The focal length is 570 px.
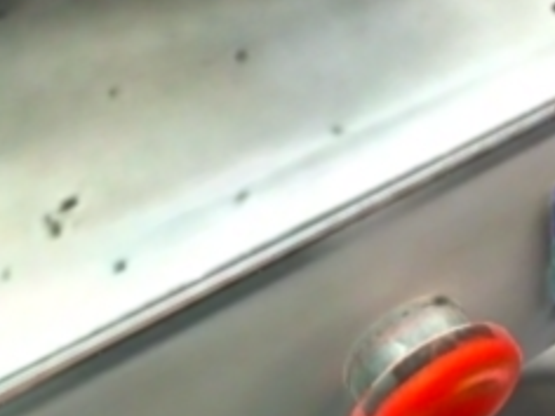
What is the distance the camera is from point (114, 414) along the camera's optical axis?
117mm

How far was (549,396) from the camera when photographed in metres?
0.304

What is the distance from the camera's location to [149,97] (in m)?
0.118

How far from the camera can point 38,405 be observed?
108 millimetres

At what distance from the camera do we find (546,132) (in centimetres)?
10.7

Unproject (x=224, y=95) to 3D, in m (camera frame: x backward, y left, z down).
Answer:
(-0.115, 0.008, -0.024)

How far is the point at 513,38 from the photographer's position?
107 millimetres

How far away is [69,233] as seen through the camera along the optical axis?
0.356 ft

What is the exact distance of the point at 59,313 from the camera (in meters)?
0.102

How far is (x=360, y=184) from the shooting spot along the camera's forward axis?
101mm
